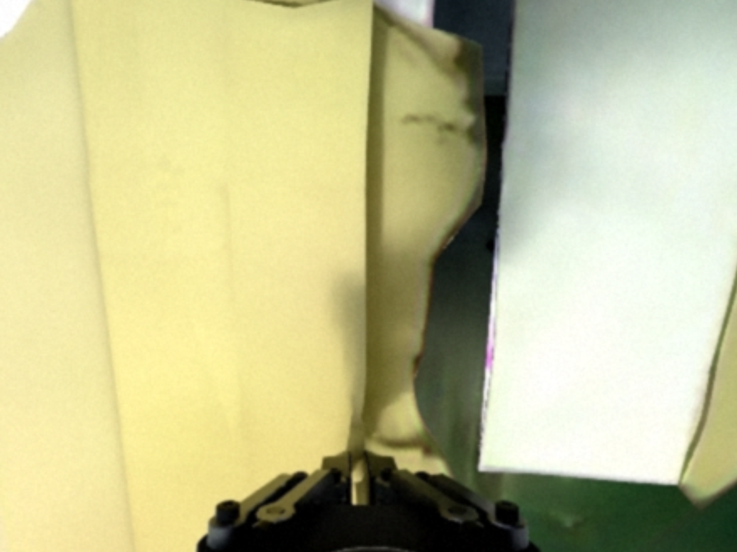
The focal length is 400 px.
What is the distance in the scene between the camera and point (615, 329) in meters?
0.325

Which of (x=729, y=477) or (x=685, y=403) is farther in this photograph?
(x=729, y=477)

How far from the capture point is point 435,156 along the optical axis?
0.208 meters

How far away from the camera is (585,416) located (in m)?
0.354

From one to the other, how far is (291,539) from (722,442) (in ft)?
1.370

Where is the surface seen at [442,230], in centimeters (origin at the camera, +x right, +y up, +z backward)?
(3.9, 2.4, -21.8)

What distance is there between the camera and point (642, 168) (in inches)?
11.12

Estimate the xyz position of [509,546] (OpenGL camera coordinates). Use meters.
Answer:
(0.036, -0.071, -0.107)

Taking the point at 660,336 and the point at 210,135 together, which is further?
the point at 660,336

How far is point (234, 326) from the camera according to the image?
241 millimetres

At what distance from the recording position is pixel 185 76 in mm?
205

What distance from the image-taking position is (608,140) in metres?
0.275

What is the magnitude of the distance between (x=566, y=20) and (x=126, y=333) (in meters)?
0.340

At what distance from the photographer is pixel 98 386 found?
27.4 centimetres

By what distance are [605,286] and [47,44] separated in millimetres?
398

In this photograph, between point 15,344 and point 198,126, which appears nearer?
point 198,126

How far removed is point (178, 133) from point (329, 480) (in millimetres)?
191

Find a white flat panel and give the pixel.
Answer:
[674, 67]
